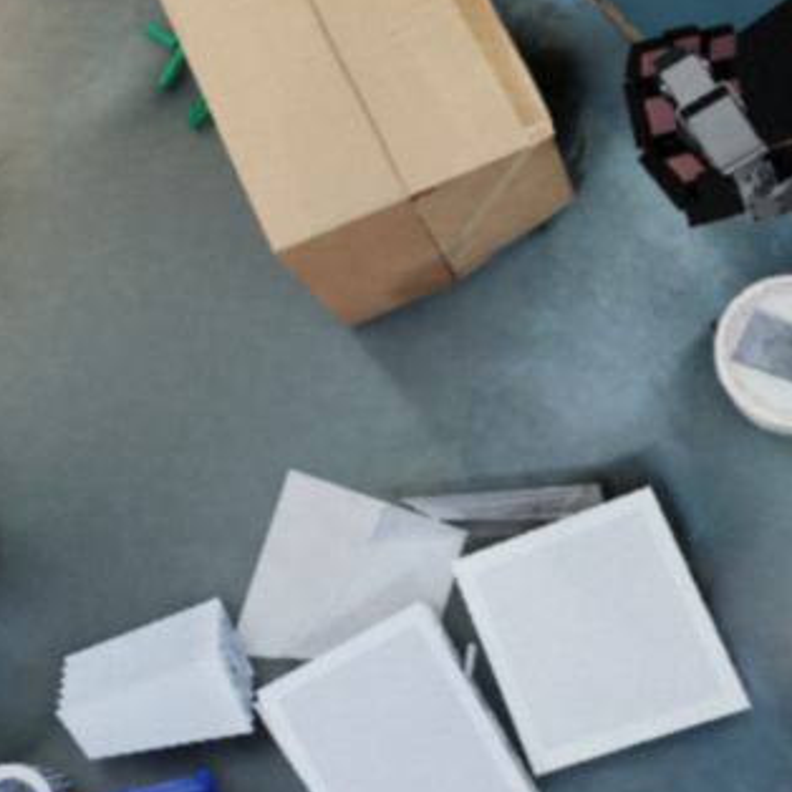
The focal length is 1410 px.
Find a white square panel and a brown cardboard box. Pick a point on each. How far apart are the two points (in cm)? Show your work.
White square panel: pixel (586, 667), depth ~ 115.2 cm
Brown cardboard box: pixel (351, 69), depth ~ 109.3 cm
Offset in the image plane ~ 52.3 cm
Depth offset = 115.2 - 109.3 = 5.9 cm
Straight-line distance = sqrt(offset in the image plane**2 + depth offset**2) = sqrt(52.3**2 + 5.9**2) = 52.6 cm
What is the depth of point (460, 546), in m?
1.228
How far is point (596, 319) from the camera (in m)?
1.247
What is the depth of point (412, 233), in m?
1.126
